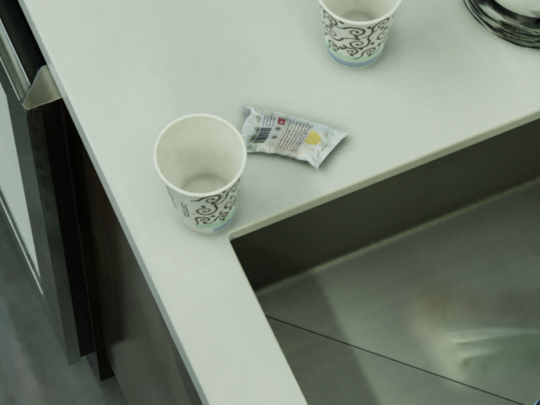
Does the paper cup at pixel <194, 179> have a width larger than 0.2 m?
A) Yes B) No
Answer: B) No
Next, the distance between the snack packet at pixel <272, 127> and the paper cup at pixel <194, 179>.
A) 0.04 m B) 0.10 m C) 0.06 m
Answer: B) 0.10 m
